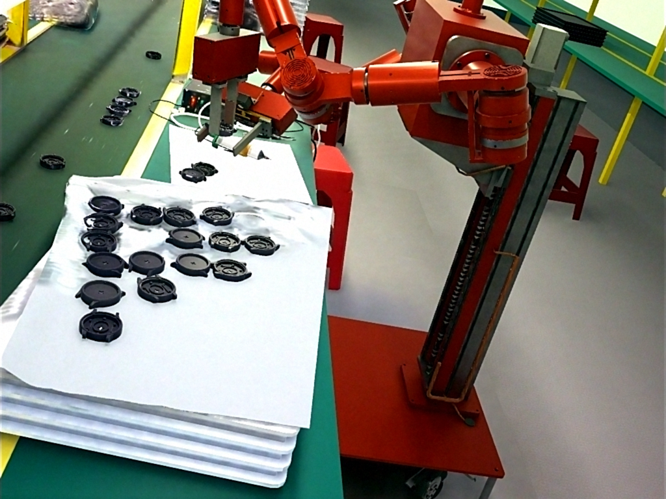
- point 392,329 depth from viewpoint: 2.14 m
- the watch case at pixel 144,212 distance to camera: 1.13 m
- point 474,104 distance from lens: 1.21 m
